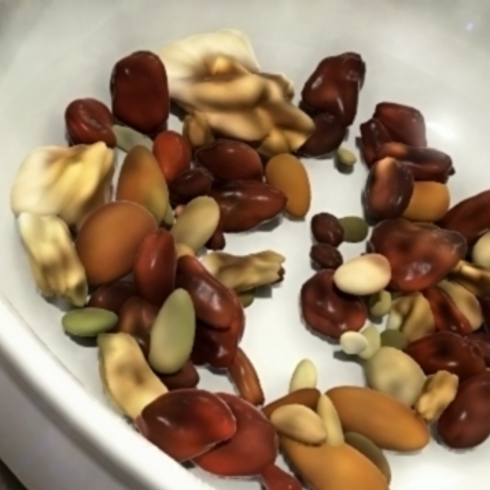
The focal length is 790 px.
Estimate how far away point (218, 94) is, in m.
0.172
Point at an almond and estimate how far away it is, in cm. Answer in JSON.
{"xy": [350, 474], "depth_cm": 13.3}
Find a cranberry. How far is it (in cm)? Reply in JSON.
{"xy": [221, 157], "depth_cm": 16.9}
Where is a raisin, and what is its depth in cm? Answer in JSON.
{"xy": [335, 313], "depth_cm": 16.0}
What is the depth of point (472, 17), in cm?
19.2
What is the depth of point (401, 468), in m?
0.147
